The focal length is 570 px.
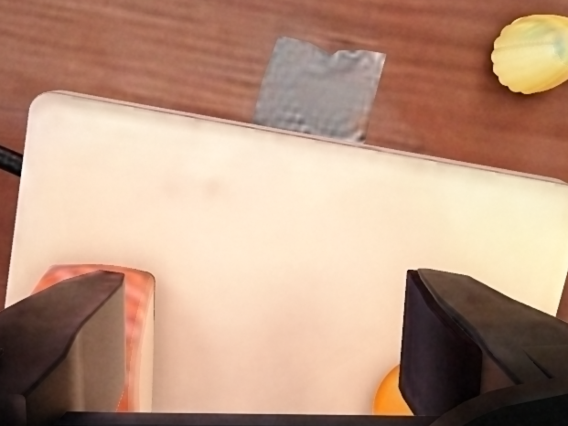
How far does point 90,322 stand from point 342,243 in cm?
8.1

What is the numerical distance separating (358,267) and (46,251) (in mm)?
81

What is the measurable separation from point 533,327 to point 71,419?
59 millimetres

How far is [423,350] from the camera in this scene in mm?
93

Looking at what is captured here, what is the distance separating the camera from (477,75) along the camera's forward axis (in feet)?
0.79

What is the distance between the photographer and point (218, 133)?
0.14 m

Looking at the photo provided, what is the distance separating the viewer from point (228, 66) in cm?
23.7

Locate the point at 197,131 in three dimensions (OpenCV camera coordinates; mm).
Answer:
(-22, -21, 144)

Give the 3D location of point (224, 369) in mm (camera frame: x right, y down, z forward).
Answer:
(-16, 42, 154)

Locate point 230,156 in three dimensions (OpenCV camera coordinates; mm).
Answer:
(-14, -14, 145)

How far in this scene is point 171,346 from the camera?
153mm

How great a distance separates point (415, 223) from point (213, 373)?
0.218ft

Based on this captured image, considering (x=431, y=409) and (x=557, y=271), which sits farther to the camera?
(x=557, y=271)

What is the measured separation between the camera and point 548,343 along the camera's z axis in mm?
71

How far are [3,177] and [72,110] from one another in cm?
12.0

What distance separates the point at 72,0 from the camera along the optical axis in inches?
9.07

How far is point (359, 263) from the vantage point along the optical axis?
151mm

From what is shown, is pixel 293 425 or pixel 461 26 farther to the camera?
pixel 461 26

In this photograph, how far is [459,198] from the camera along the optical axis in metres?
0.15

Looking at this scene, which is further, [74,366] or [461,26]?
[461,26]

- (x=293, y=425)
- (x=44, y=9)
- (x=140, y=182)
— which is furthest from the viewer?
(x=44, y=9)

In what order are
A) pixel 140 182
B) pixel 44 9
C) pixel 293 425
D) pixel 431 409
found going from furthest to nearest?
1. pixel 44 9
2. pixel 140 182
3. pixel 431 409
4. pixel 293 425

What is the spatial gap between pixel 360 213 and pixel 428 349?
0.206 ft
